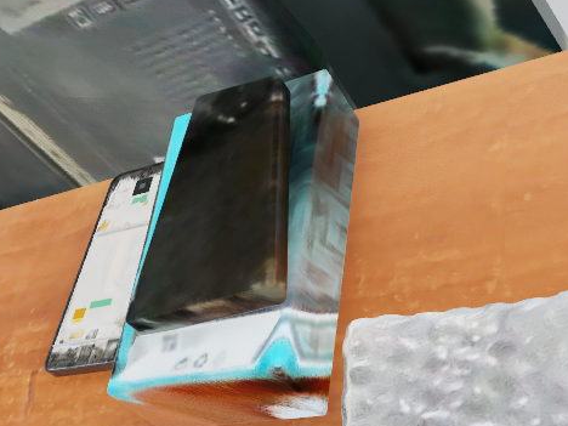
> what is distance of the black rectangular slab seen at 232,217 to the camera
Answer in cm.
It's roughly 37.2cm from the lens.
> Compared with point 283,336, is point 259,149 farther from the camera? True or false?
true
> Along the viewing direction, how far away is point 206,414? Answer in cm.
Estimated at 37.2cm.
